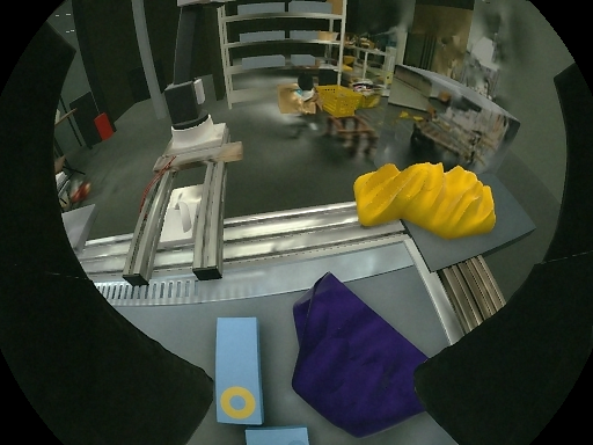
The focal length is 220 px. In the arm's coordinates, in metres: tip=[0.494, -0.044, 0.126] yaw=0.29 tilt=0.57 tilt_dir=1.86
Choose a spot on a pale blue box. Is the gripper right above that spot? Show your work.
Pale blue box: pixel (242, 392)
Going straight down, the gripper lands at: (303, 378)
Error right in the image ≈ -0.055 m
Error up in the image ≈ -0.017 m
Image right, in the arm's axes = (cos(yaw), sin(yaw)) = (cos(0.29), sin(0.29)) = (0.958, 0.286)
Image up, in the arm's axes = (-sin(yaw), cos(yaw)) = (-0.286, 0.958)
Move = error right × image right + error up × image up = -0.055 × (0.958, 0.286) + (-0.017) × (-0.286, 0.958) = (-0.048, -0.032) m
Target = tip + move = (0.494, -0.044) + (-0.048, -0.032) = (0.446, -0.076) m
Length of the move = √((-0.048)² + (-0.032)²) = 0.058 m
Lined up (within 0.02 m)? 0.058 ≥ 0.02, so no
